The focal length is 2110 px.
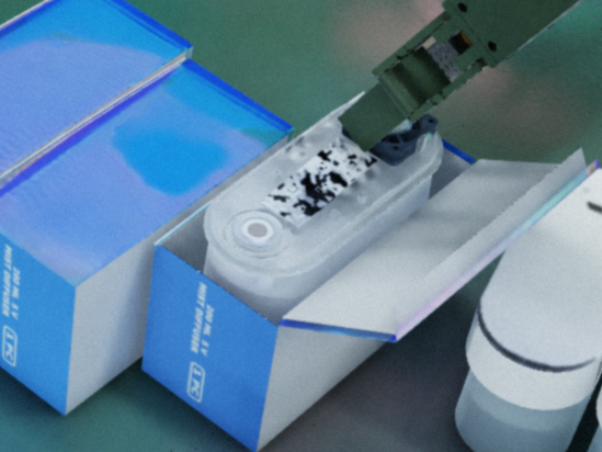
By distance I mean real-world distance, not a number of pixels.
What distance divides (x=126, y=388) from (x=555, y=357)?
0.770 feet

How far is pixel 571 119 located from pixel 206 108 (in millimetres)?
295

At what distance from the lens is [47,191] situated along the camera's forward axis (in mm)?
1103

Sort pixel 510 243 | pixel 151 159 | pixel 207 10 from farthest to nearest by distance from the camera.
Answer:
pixel 207 10
pixel 151 159
pixel 510 243

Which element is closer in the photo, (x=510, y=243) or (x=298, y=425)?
(x=510, y=243)

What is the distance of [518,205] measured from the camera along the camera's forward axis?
106.3cm

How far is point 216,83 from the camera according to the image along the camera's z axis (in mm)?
1181

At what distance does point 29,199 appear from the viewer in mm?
1097

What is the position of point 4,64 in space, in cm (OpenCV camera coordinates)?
(-16.4, -9.0, 117.0)

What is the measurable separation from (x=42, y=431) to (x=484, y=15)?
332mm

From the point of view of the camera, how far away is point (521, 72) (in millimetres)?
1382

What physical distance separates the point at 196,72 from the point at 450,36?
0.716 ft

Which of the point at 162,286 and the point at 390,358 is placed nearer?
the point at 162,286

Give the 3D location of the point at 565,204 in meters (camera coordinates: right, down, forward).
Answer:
(0.146, -0.012, 1.168)

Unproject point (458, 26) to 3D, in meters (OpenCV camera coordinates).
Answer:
(0.075, -0.094, 0.999)

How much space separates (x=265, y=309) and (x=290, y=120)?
262 mm

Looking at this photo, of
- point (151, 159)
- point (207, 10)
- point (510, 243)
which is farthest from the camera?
point (207, 10)

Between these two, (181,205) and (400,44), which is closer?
(181,205)

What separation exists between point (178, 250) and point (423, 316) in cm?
16.0

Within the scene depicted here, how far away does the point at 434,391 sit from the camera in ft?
3.85

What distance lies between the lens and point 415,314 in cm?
100.6

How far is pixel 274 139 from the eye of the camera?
1154 mm

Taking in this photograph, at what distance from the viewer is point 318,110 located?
1330 millimetres
